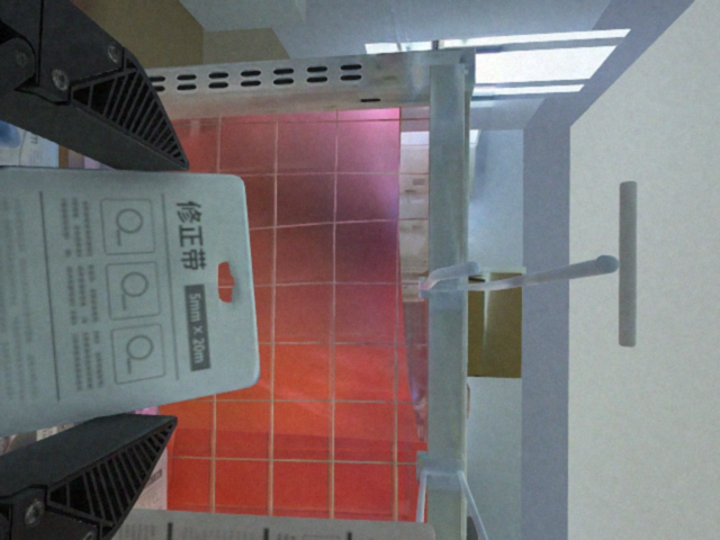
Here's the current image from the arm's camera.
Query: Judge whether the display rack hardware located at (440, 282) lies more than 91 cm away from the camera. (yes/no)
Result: no
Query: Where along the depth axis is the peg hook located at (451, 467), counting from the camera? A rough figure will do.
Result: about 40 cm
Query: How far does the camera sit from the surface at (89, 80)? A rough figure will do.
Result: about 12 cm
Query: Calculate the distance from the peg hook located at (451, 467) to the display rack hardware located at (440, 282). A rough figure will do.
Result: about 15 cm
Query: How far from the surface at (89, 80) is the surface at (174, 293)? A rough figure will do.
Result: about 8 cm
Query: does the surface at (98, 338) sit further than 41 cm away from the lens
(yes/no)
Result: no
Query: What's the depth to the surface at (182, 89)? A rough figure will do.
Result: about 48 cm
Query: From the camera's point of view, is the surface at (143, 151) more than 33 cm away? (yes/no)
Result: no
